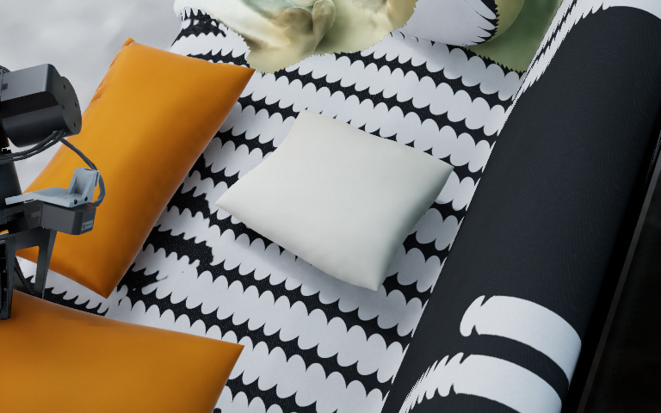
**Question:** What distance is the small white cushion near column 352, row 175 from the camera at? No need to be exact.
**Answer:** approx. 1.5 metres

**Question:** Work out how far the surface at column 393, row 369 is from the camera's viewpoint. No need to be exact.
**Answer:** approx. 1.4 metres

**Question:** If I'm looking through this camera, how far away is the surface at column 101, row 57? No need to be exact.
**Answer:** approx. 2.3 metres

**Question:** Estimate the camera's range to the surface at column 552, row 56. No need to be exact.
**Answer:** approx. 1.5 metres

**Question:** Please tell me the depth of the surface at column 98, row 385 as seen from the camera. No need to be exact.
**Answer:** approx. 1.1 metres

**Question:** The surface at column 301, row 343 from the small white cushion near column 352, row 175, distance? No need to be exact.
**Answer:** approx. 0.2 metres

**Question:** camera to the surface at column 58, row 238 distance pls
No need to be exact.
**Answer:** approx. 1.4 metres

